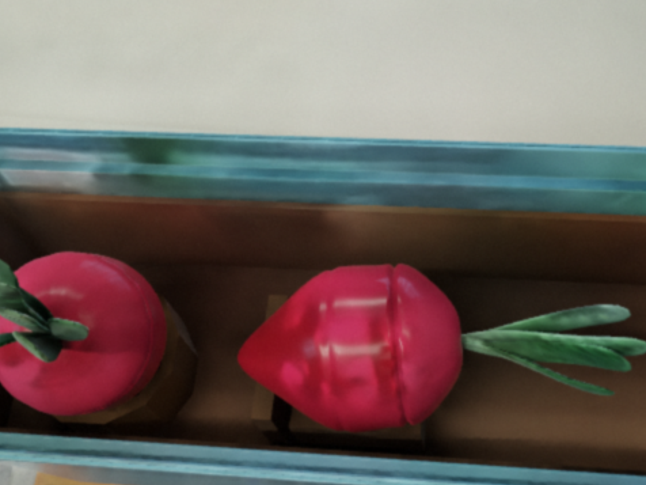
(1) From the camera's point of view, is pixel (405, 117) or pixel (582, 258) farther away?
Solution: pixel (405, 117)
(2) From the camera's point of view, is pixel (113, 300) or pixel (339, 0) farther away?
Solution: pixel (339, 0)
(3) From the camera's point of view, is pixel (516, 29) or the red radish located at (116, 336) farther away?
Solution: pixel (516, 29)
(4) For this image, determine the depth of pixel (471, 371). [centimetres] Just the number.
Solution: 30.6
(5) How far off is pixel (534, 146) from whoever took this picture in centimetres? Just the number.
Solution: 26.7
